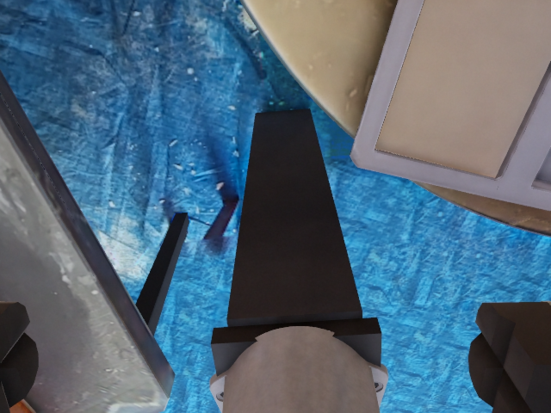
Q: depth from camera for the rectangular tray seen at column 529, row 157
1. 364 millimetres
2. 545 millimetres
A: 1
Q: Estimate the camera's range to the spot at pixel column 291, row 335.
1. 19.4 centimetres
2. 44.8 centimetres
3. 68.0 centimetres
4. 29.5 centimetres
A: 2
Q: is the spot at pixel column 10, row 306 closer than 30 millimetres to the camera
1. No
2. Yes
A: 1
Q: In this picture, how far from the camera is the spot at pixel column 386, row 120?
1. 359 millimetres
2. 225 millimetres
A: 1
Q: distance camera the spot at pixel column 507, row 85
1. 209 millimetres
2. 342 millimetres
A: 2
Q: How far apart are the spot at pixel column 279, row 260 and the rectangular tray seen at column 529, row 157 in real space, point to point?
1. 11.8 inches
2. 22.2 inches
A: 1
